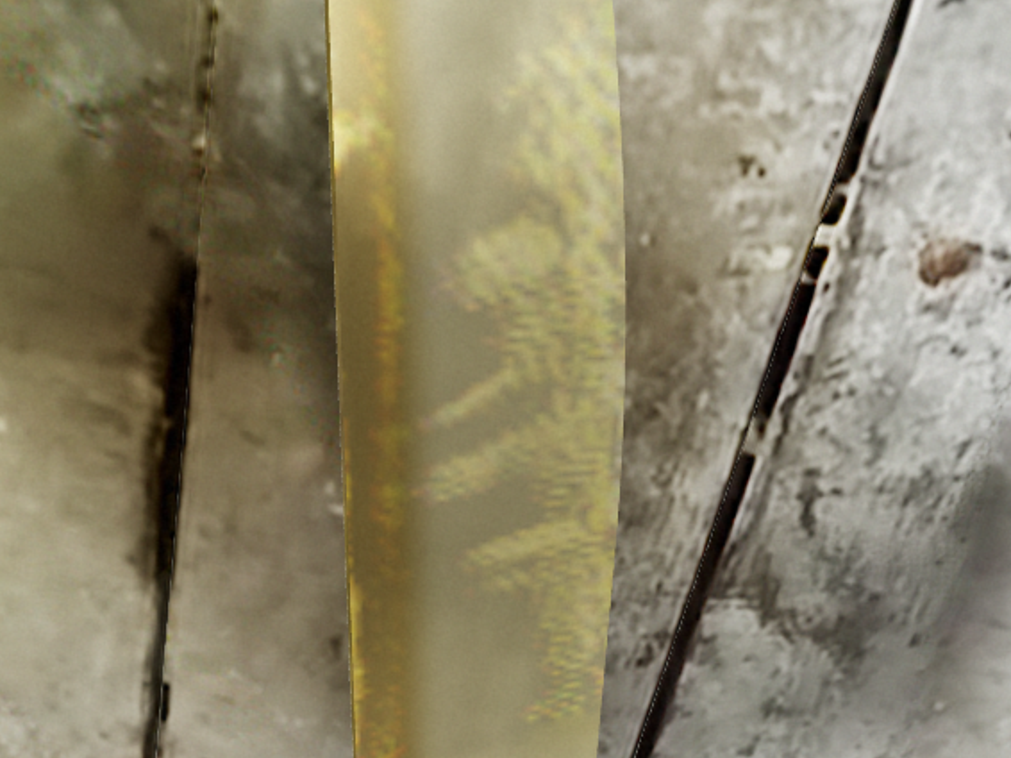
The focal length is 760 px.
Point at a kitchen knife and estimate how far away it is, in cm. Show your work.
Location: (472, 447)
Endpoints: (341, 455), (621, 445)
Size in the image = sqrt((621 - 341)**2 + (455 - 445)**2) = 280 px
Physical size ~ 2.2 cm
Distance from the camera = focal length * physical size / size in the image = 760 * 2.2 / 280 = 6.0 cm
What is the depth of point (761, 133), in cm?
10.4
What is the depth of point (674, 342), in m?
0.113
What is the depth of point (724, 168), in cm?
10.5
